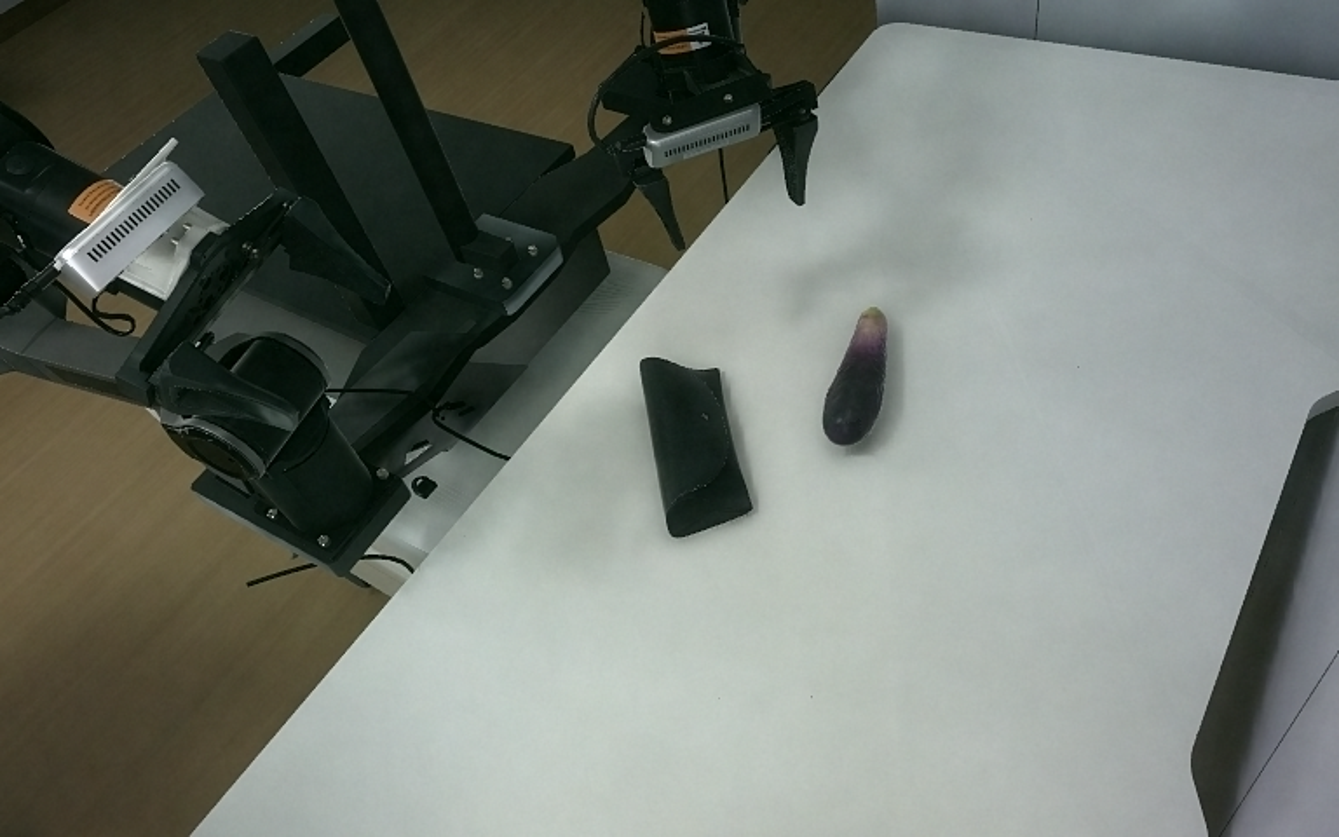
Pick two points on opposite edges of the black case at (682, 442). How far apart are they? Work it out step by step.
True size ≈ 7.1 cm
Opposite edges: (653, 450), (732, 431)
Size in pixels = √((732 − 653)² + (450 − 431)²) = 81 px
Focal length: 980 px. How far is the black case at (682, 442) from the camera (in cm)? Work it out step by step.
Depth = focal length × true size / size in pixels = 980 × 7.1 / 81 = 85.9 cm
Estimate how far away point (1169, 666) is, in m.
0.65
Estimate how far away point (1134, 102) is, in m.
1.03
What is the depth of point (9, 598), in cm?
191.7
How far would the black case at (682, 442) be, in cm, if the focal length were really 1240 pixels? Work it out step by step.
Depth = focal length × true size / size in pixels = 1240 × 7.1 / 81 = 108.7 cm
